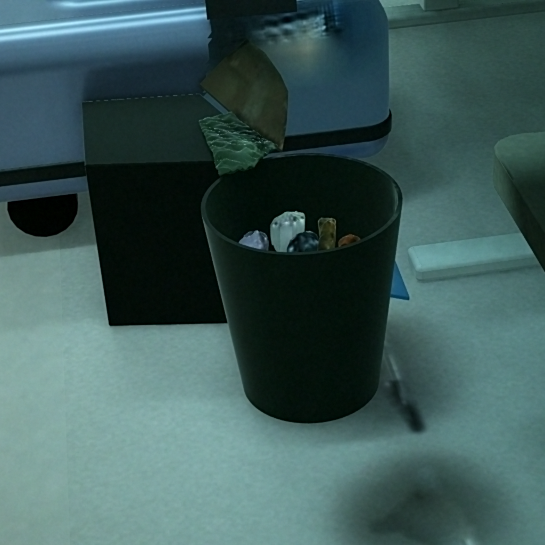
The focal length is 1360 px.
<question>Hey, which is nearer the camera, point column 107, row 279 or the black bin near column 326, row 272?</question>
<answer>The black bin near column 326, row 272.</answer>
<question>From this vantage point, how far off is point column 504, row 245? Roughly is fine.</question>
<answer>7 ft.</answer>
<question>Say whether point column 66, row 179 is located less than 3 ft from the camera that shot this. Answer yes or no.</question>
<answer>No.</answer>
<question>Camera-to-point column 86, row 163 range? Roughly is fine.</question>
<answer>6 ft.</answer>
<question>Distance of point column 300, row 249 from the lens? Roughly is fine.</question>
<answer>6 ft.</answer>
